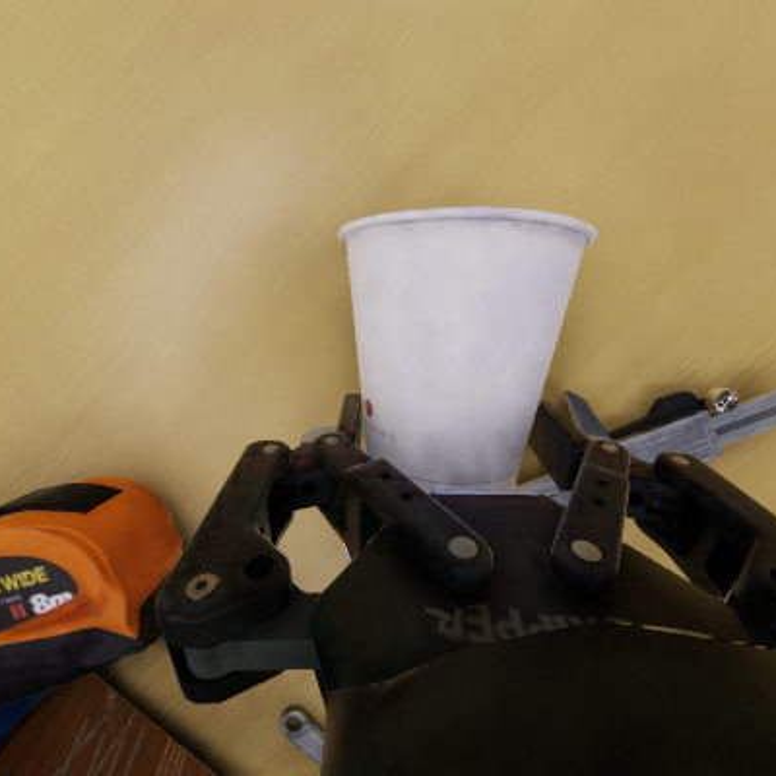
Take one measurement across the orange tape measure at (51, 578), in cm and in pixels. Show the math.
Real size ≈ 7.9 cm
Edge pixels: (17, 498), (92, 672)
Apparent size = √((92 − 17)² + (672 − 498)²) = 189 px
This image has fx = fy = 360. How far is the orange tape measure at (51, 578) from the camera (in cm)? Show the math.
Distance from the camera = focal length × real size / apparent size = 360 × 7.9 / 189 = 15.0 cm
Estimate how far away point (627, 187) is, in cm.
17.9
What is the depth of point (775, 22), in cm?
17.3
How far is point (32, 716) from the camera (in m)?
0.161
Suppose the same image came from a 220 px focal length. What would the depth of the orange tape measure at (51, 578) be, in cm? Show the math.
Distance from the camera = focal length × real size / apparent size = 220 × 7.9 / 189 = 9.2 cm
